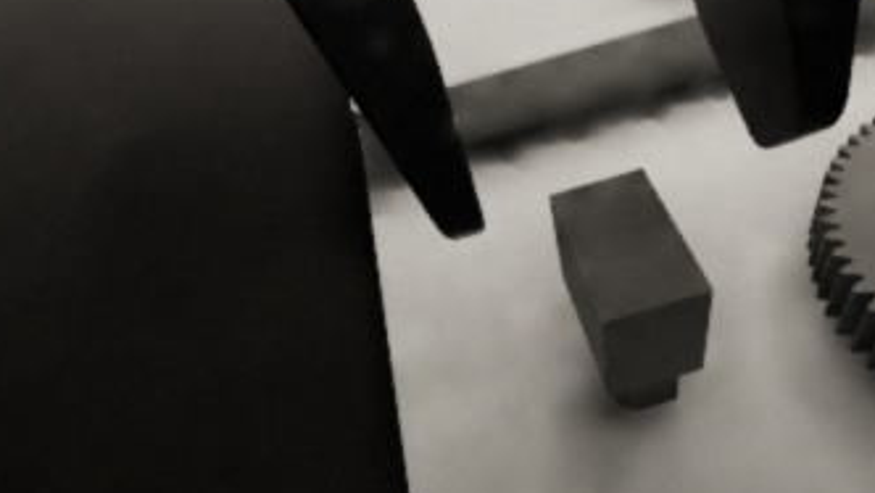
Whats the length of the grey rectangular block 29 mm.
